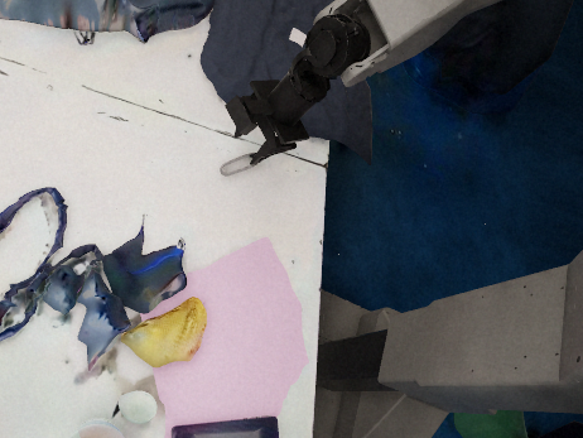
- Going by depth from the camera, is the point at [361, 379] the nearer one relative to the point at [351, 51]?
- nope
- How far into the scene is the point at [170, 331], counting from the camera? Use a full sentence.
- The estimated depth of the point at [170, 331] from the camera is 55.8cm.
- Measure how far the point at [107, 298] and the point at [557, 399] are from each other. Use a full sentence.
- The point at [107, 298] and the point at [557, 399] sit about 67.6cm from each other.
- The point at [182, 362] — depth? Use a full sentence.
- In this image, the depth of the point at [182, 362] is roughly 57.2cm.
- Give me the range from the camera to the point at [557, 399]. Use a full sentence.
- The estimated depth of the point at [557, 399] from the camera is 60.0cm.
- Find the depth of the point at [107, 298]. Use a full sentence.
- The image puts the point at [107, 298] at a depth of 52.7cm.
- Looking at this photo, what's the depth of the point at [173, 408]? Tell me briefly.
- From the lens, the point at [173, 408] is about 53.9cm away.
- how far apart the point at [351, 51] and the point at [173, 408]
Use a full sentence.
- distance from the point at [351, 51] to the point at [173, 408] is roughly 53.3cm
